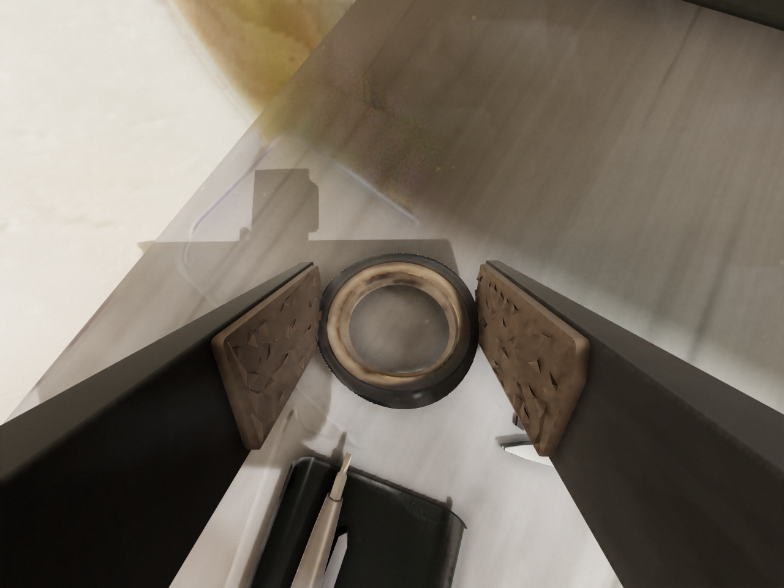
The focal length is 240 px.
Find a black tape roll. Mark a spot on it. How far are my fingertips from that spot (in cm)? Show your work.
Where the fingertips would meet: pixel (398, 299), depth ≈ 8.1 cm
Black tape roll: pixel (338, 346), depth ≈ 7.5 cm
Forward = object depth - fingertip depth = 7.5 - 8.1 = -0.6 cm
Right of the fingertips ≈ -1.9 cm
Down from the fingertips ≈ 1.5 cm
Straight-line distance = sqrt(forward^2 + right^2 + down^2) = sqrt((-0.6)^2 + (-1.9)^2 + 1.5^2) = 2.5 cm
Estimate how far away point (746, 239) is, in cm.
11.1
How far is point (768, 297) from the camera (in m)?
0.104
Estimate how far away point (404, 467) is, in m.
0.095
